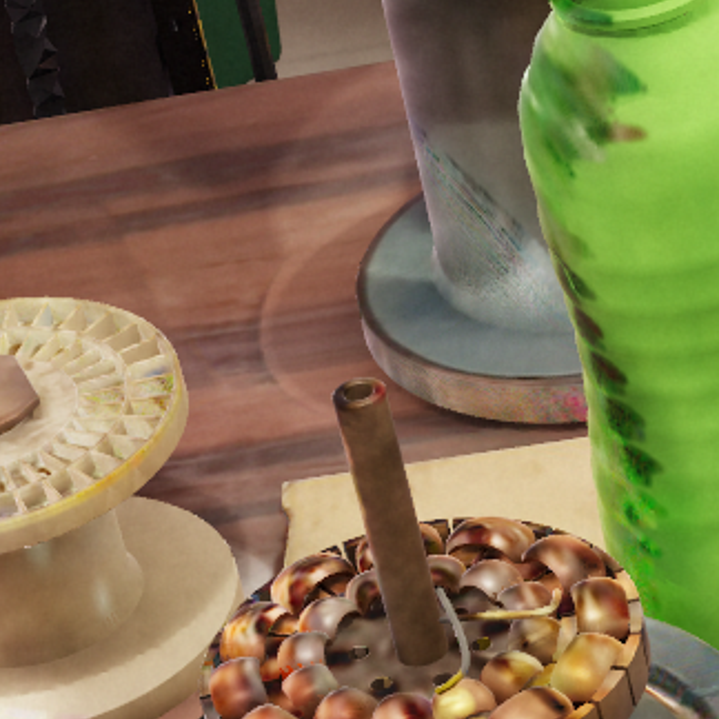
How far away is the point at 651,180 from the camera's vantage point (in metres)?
1.95

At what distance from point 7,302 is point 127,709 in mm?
142

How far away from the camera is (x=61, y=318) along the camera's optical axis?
2.16 meters

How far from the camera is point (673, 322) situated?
1.98 metres

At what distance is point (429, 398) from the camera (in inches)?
87.61

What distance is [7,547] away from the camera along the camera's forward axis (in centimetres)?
206.7

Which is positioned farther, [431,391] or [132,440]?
[431,391]

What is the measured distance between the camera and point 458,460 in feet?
7.21

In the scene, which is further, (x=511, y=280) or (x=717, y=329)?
(x=511, y=280)

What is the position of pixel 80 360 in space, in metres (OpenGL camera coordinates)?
(-0.086, 0.000, -2.132)

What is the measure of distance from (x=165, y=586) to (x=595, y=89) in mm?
281

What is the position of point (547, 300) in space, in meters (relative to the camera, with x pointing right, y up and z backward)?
(0.060, 0.019, -2.213)

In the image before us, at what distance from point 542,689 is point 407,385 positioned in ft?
1.08

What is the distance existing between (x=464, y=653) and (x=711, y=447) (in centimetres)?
12.6

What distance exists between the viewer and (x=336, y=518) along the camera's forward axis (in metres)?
2.18

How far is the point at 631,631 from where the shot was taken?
6.360 ft
